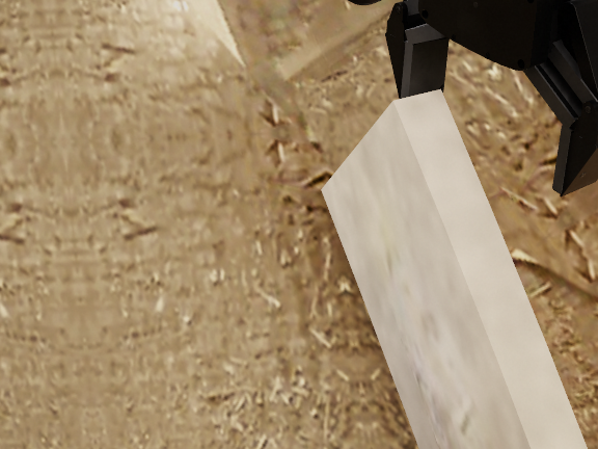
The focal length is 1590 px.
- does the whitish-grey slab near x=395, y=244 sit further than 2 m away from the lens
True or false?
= False.
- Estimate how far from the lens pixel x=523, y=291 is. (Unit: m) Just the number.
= 0.809
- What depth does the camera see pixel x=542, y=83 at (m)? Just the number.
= 0.776
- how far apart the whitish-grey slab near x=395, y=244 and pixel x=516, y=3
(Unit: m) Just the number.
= 0.192
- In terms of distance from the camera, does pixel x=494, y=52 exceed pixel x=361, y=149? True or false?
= False.
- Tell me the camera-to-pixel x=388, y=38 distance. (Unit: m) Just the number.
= 0.858
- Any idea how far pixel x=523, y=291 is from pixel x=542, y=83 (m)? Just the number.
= 0.108
